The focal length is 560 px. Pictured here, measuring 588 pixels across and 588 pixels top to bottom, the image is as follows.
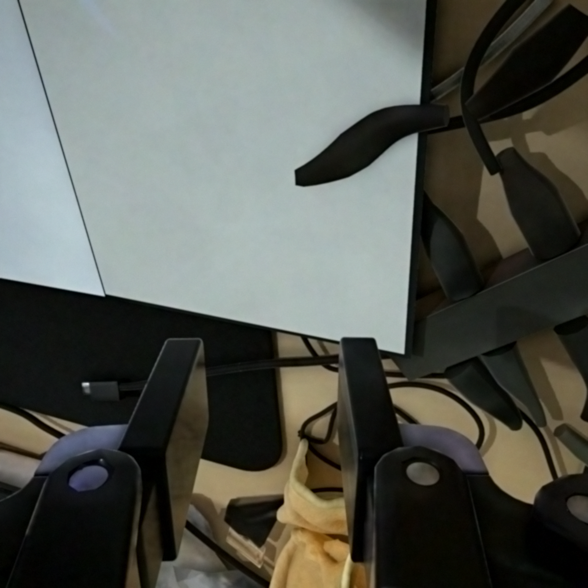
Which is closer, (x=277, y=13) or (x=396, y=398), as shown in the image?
(x=277, y=13)

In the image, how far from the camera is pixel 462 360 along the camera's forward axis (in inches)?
8.05

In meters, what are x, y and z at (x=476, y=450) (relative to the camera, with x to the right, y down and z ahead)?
(0.027, 0.023, 0.084)

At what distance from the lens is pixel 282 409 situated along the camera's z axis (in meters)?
0.281

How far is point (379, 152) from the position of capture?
16.5 centimetres

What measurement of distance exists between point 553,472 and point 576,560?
0.626 ft

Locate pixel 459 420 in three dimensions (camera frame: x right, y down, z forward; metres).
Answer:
(0.072, 0.055, 0.244)

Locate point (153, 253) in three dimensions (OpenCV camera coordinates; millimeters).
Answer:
(-57, -16, 225)

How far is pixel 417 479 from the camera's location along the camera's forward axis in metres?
0.070

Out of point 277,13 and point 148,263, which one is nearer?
point 277,13

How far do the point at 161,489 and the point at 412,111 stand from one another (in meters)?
0.120

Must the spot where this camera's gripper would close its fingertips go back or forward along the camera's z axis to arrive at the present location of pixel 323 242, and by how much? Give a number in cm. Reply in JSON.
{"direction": "forward", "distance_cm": 7.5}

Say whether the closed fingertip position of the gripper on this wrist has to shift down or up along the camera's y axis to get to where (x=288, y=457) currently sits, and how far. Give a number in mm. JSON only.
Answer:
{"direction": "down", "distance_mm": 70}

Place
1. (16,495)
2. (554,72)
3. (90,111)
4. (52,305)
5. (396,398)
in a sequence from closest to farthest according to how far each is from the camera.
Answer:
(16,495), (554,72), (90,111), (396,398), (52,305)

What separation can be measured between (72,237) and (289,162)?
0.368 feet

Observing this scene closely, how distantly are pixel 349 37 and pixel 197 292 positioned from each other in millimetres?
116

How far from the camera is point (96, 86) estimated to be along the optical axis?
0.631ft

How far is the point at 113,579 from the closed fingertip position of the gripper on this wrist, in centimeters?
6.3

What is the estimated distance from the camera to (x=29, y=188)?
0.233 m

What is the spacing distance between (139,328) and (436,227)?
16.4 cm

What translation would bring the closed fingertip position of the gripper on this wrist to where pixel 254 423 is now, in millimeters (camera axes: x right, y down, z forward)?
(-15, 49, 172)

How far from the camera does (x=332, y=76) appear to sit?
6.30 inches

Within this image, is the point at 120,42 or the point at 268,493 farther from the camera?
the point at 268,493

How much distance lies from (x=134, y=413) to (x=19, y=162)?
7.05 inches

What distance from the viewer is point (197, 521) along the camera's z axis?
1.201 feet

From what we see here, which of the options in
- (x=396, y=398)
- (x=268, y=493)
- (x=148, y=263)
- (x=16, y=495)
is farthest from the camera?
(x=268, y=493)

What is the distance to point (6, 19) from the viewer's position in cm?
19.3
